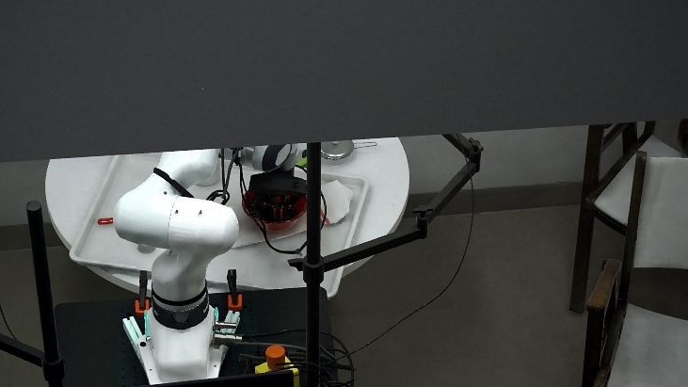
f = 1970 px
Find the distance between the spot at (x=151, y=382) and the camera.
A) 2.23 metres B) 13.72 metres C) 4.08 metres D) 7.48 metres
C) 4.08 metres
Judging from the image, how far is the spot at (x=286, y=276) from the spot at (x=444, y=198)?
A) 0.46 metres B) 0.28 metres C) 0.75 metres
C) 0.75 metres
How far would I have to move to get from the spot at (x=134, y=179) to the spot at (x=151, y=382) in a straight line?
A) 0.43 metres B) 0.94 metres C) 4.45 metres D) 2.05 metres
B) 0.94 metres
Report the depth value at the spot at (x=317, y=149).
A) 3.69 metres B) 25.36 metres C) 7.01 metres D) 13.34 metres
A) 3.69 metres
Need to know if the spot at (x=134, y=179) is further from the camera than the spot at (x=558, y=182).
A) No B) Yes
A) No
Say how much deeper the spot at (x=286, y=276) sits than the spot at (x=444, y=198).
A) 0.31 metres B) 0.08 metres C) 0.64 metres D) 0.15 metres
C) 0.64 metres
